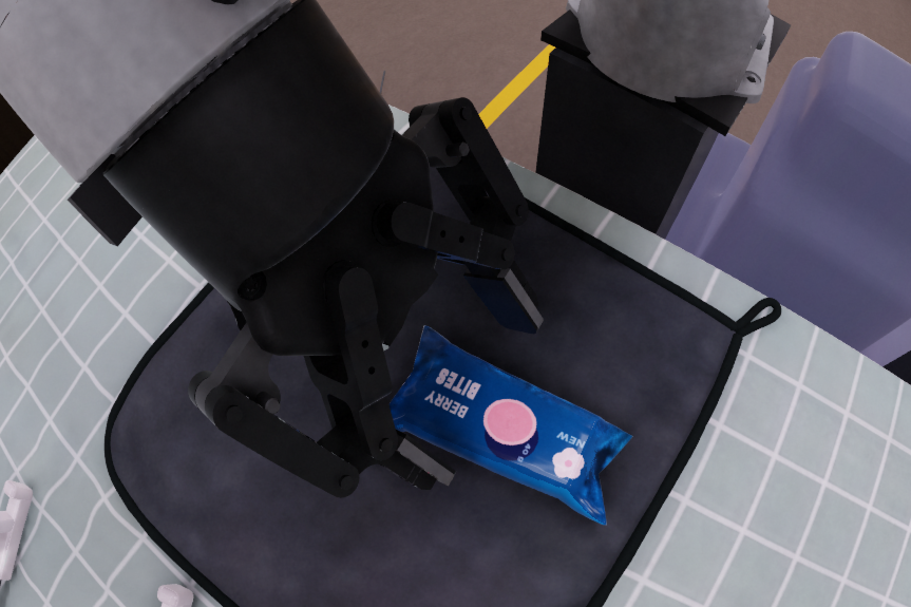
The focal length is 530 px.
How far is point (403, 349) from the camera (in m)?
0.283
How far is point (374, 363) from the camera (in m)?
0.158
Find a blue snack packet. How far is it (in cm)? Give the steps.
Pixel: (508, 409)
Opposite edges: (408, 376), (605, 467)
Span in pixels = √((605 − 408)² + (467 − 376)²) = 217 px
Actual span ≈ 10.1 cm
Depth = focal length × actual span ÷ span in pixels = 530 × 10.1 ÷ 217 = 24.7 cm
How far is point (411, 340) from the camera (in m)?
0.285
